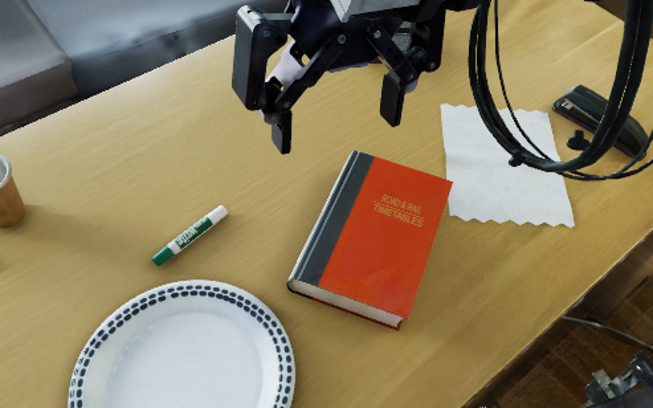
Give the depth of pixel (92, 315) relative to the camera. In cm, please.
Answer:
Roughly 78.2 centimeters
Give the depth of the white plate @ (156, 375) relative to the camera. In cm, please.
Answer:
Roughly 73.6 centimeters
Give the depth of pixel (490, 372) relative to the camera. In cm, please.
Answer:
Roughly 74.5 centimeters
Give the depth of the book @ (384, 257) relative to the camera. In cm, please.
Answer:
Roughly 78.4 centimeters
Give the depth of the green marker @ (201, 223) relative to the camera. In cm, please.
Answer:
Roughly 84.7 centimeters
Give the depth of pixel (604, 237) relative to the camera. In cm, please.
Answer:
Roughly 86.8 centimeters
